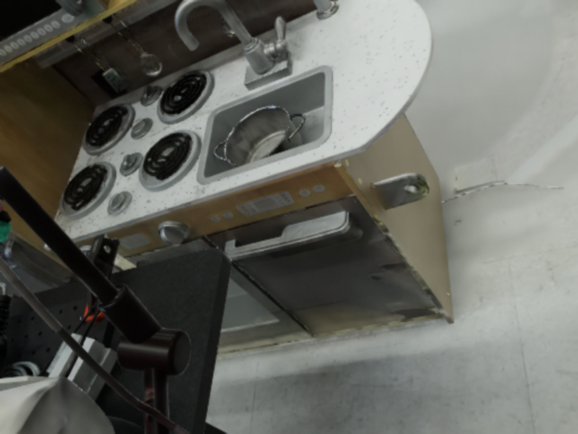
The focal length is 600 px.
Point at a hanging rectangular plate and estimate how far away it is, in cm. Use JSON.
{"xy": [112, 71], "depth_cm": 121.2}
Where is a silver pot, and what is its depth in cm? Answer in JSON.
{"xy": [266, 139], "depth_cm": 109.2}
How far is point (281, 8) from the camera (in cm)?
113.3
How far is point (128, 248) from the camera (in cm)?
113.1
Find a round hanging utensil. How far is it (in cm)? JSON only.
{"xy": [152, 67], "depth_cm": 119.1}
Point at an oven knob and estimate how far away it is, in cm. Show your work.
Location: (171, 235)
Opposite edges: (160, 235), (187, 235)
Size in the image = 187 - 160 = 27 px
Physical size ≈ 4.7 cm
Depth = focal length * physical size / size in the image = 600 * 4.7 / 27 = 104.4 cm
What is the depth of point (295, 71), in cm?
105.3
